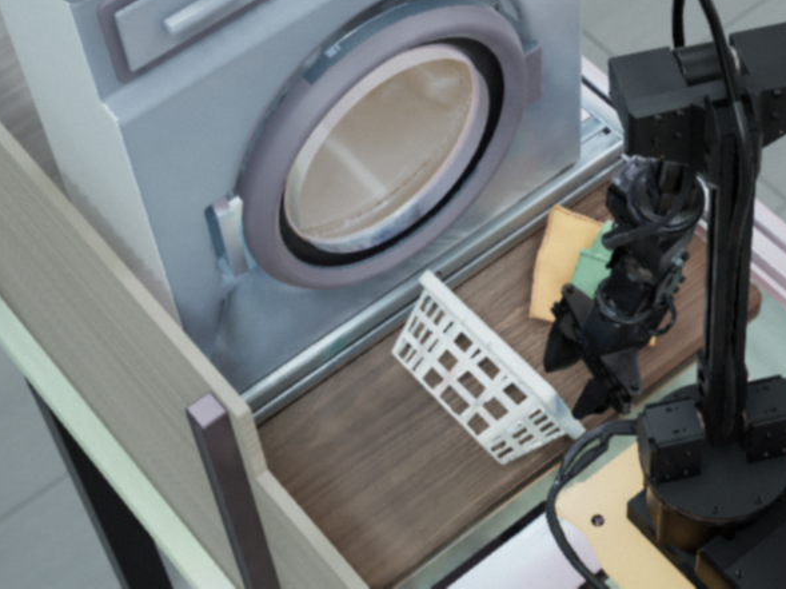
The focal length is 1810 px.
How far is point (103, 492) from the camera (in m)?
2.000
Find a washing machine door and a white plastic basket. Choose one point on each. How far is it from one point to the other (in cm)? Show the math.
Washing machine door: at (388, 84), depth ≈ 124.7 cm
White plastic basket: at (501, 429), depth ≈ 131.4 cm
Gap across the image ≈ 25.7 cm
Depth gap = 131.4 − 124.7 = 6.7 cm
Straight-line distance = √(gap across the image² + depth gap²) = √(25.7² + 6.7²) = 26.6 cm
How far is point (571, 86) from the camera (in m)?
1.411
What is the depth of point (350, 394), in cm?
141.6
